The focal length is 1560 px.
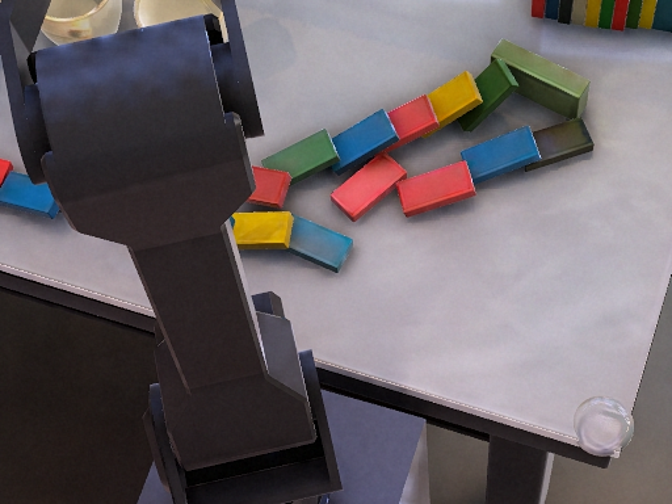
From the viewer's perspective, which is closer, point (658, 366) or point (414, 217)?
point (414, 217)

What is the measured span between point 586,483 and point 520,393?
0.482 metres

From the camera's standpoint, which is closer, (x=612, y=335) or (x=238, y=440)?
(x=238, y=440)

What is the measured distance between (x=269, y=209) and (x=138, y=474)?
1.627 feet

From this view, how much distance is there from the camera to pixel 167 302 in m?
0.640

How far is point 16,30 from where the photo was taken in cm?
55.1

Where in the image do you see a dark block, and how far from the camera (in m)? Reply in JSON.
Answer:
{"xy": [559, 148], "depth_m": 0.940}

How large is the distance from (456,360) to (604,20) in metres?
0.242

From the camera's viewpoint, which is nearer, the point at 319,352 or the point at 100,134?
the point at 100,134

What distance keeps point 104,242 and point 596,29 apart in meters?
0.334

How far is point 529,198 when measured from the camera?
3.072 ft

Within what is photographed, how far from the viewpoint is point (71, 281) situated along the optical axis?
934 millimetres

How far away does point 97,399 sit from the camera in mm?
1402

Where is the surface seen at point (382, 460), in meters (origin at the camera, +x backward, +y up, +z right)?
(-0.875, -0.116, 0.026)

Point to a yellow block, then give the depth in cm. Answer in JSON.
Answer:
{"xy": [260, 236], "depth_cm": 92.1}

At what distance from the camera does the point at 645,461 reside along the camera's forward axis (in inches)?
52.87

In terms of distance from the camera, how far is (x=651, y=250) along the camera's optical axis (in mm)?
917

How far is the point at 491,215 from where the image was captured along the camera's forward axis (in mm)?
933

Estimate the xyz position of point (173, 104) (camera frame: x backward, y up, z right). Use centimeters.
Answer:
(-52.3, 4.9, -5.4)

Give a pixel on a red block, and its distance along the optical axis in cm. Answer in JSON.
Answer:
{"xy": [381, 184], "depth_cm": 93.8}

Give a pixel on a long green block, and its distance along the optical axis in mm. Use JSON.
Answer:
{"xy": [542, 87], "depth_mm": 942}
